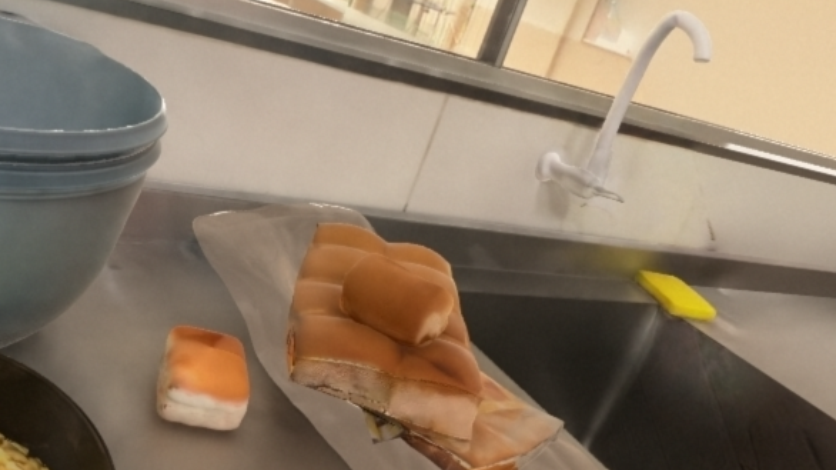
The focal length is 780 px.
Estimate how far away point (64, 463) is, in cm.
44.8
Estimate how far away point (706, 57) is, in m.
0.900
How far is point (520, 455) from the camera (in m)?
0.650
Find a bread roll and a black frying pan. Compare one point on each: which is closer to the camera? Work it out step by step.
Bread roll: pixel (220, 380), depth: about 57.7 cm
Black frying pan: pixel (70, 443), depth: about 44.8 cm
Compare the depths: 44.8 < 57.7
Closer: black frying pan
